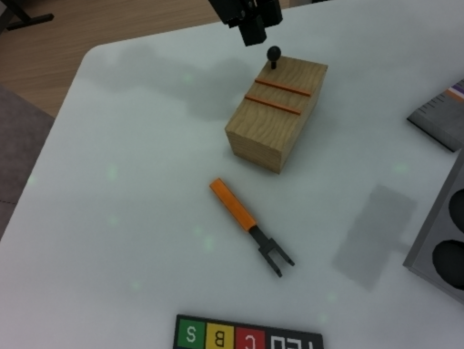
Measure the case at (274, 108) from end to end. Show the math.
Real size ≈ 11.0 cm
Edge pixels: (247, 160), (300, 59)
Size in pixels = √((300 - 247)² + (160 - 59)²) = 114 px
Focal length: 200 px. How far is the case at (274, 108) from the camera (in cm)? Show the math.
Distance from the camera = focal length × real size / size in pixels = 200 × 11.0 / 114 = 19.3 cm
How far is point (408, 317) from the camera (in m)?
0.150
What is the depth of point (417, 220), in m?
0.171
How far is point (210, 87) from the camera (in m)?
0.283
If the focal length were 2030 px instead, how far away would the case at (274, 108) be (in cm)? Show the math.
Distance from the camera = focal length × real size / size in pixels = 2030 × 11.0 / 114 = 195.9 cm
